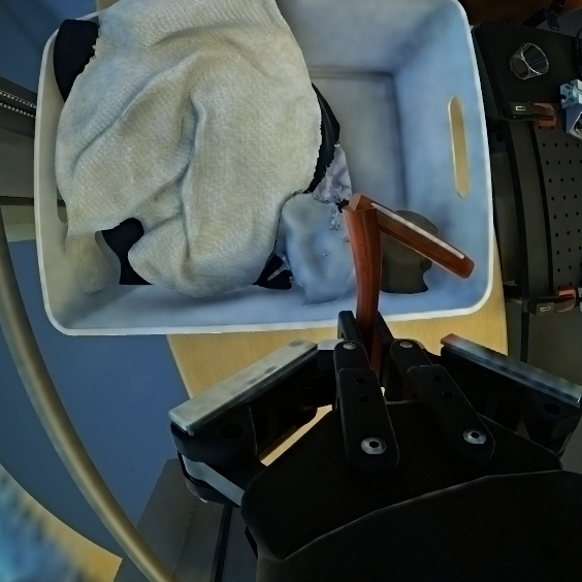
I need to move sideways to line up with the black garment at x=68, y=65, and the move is 232 millimetres to the left.
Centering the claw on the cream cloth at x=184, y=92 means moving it 120 millimetres to the left and 146 millimetres up.
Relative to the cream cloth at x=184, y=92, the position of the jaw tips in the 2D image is lower.
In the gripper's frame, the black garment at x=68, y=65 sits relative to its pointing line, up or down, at 193 millimetres up.
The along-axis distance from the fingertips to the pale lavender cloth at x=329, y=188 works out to 215 millimetres.
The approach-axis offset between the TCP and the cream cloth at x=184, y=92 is 109 millimetres.
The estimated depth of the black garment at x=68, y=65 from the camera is 206 millimetres.
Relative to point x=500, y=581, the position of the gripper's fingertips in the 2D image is higher.
